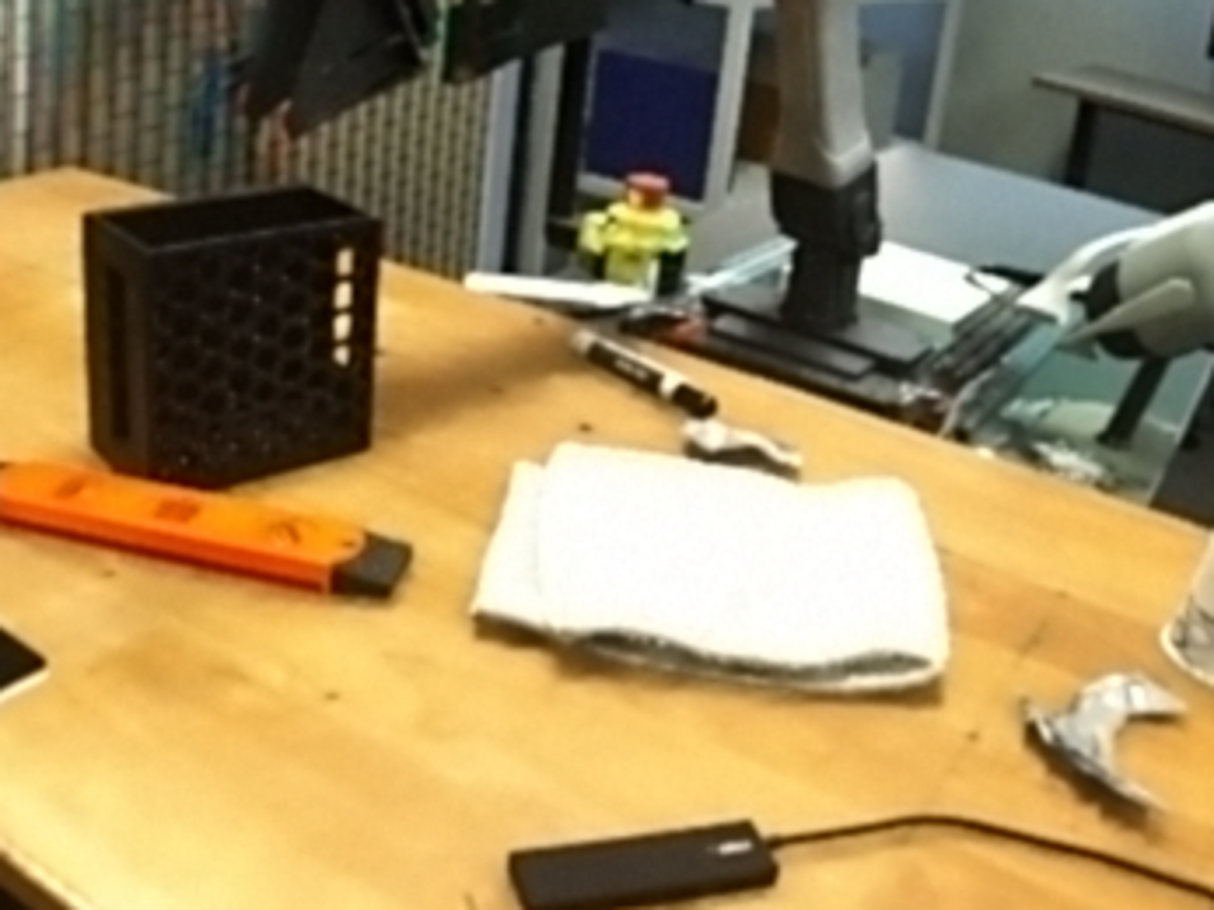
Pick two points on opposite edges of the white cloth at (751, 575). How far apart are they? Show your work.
Real size ≈ 21.6 cm
Opposite edges: (489, 547), (944, 597)
Size in pixels = √((944 - 489)² + (597 - 547)²) = 458 px
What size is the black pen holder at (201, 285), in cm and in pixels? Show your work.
Real size ≈ 15.6 cm
Opposite edges: (228, 189), (239, 486)
Size in pixels = √((239 - 228)² + (486 - 189)²) = 297 px
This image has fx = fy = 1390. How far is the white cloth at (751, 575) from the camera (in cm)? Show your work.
Depth = focal length · real size / size in pixels = 1390 · 21.6 / 458 = 65.6 cm
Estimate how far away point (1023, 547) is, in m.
0.729
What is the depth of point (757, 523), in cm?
69.6
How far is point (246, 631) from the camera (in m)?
0.583
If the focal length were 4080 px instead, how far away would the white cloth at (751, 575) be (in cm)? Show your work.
Depth = focal length · real size / size in pixels = 4080 · 21.6 / 458 = 192.4 cm
